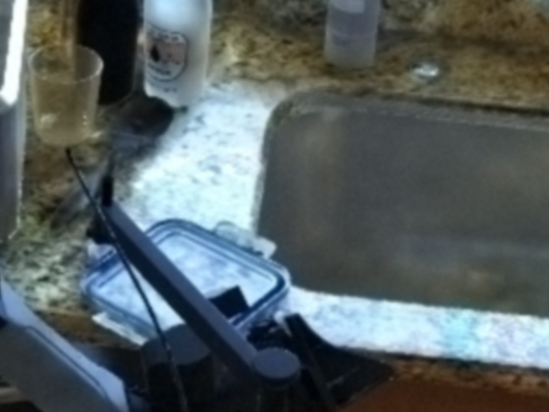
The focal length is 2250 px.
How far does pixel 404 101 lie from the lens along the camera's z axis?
2.677m

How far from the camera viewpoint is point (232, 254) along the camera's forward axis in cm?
238.4

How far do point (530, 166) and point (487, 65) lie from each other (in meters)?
0.133

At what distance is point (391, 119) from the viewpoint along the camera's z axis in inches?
107.32

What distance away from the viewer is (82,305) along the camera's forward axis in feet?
7.577

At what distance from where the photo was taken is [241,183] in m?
2.504

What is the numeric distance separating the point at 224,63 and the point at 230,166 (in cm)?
21.5

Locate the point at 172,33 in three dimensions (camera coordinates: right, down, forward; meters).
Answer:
(-0.116, -0.196, 2.552)

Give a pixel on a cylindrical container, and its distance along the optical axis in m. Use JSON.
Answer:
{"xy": [342, 46], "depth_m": 2.693}

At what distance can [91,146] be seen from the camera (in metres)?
2.541

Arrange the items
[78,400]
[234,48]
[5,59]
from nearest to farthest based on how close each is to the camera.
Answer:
1. [78,400]
2. [5,59]
3. [234,48]

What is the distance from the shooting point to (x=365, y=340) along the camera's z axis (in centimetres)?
229.7

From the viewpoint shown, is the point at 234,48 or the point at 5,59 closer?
the point at 5,59

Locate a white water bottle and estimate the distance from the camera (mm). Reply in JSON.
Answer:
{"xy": [170, 5], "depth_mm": 2535}

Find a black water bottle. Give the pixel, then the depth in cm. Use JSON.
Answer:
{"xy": [99, 31], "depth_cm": 254.0}

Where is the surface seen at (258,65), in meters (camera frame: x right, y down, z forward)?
(-0.019, -0.169, 2.704)

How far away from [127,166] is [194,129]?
10.8 cm

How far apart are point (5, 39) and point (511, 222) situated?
74.5cm

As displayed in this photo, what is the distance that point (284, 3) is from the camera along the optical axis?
278.2 cm

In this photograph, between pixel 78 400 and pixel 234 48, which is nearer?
pixel 78 400
